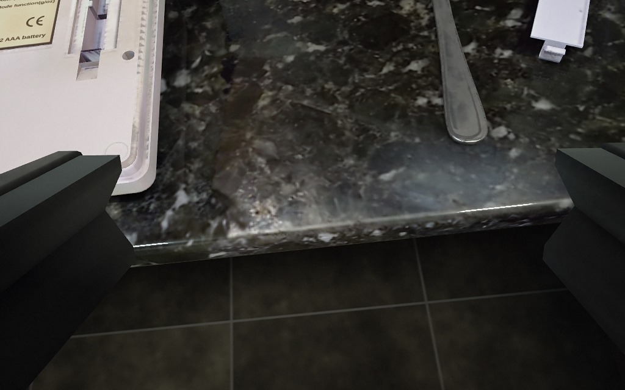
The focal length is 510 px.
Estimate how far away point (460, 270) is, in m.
1.069
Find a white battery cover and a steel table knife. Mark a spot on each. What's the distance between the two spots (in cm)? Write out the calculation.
White battery cover: pixel (554, 20), depth ≈ 29.9 cm
Steel table knife: pixel (461, 95), depth ≈ 28.6 cm
Offset in the image plane ≈ 7.5 cm
Depth offset = 29.9 - 28.6 = 1.3 cm
Distance = sqrt(offset in the image plane^2 + depth offset^2) = sqrt(7.5^2 + 1.3^2) = 7.6 cm
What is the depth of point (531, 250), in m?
1.081
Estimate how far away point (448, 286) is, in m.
1.056
